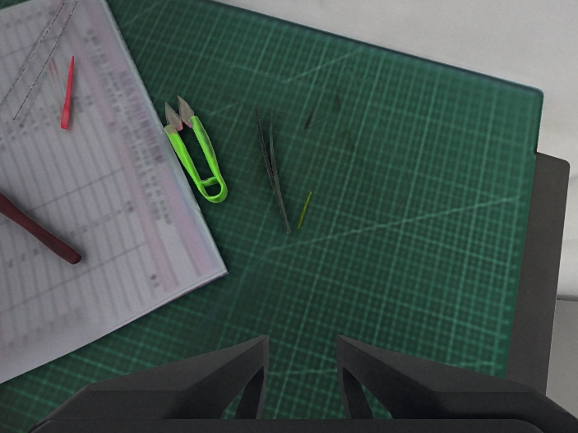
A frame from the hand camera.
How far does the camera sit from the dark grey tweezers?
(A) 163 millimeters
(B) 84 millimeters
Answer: A
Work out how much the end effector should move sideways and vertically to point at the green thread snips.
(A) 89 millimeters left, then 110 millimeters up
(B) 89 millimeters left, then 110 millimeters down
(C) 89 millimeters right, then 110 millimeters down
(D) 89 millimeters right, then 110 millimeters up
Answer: A
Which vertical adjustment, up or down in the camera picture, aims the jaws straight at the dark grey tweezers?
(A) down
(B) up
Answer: B
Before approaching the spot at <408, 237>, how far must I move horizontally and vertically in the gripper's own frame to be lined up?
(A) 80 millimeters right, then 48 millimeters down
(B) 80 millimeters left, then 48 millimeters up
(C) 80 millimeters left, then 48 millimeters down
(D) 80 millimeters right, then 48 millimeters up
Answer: D
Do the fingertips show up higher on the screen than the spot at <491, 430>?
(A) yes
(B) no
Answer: A
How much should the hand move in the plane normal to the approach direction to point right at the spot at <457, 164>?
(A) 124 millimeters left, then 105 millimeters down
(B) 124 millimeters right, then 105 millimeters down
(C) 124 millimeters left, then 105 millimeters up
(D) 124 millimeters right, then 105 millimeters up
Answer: D
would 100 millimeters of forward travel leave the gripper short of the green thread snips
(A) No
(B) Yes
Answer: A
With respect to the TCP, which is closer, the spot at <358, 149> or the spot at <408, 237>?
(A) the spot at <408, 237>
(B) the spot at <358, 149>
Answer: A
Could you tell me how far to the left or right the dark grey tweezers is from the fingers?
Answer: 12 millimeters left
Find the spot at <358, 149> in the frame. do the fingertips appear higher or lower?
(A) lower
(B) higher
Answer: A
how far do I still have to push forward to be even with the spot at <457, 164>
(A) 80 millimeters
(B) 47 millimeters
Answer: A
